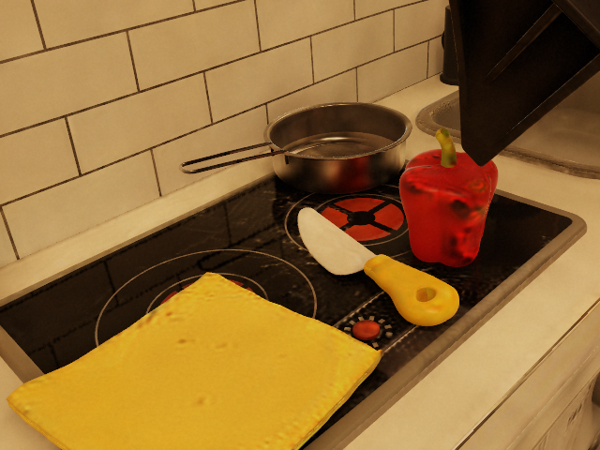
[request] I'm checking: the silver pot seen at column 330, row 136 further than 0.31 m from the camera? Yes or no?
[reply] yes
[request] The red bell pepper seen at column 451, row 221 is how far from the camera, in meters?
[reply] 0.304 m
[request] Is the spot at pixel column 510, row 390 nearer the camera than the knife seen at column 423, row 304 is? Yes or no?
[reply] yes
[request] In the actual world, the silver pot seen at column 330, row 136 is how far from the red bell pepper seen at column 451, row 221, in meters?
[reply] 0.188 m
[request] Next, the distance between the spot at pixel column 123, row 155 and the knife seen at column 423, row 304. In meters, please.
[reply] 0.219 m
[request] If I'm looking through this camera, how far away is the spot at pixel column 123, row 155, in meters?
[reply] 0.400 m
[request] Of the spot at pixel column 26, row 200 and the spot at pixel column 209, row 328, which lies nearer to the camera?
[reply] the spot at pixel column 209, row 328
